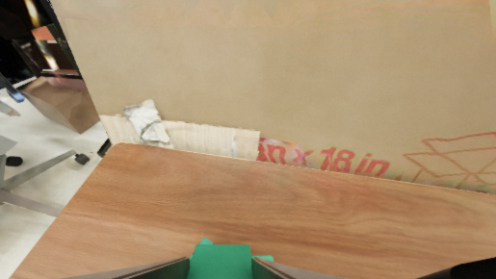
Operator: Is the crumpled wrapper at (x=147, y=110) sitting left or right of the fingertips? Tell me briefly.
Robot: Looks like left.
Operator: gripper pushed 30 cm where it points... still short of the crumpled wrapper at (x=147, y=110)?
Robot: no
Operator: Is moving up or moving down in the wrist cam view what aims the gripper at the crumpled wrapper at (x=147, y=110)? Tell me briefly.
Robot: It has to go up to point at the crumpled wrapper at (x=147, y=110).
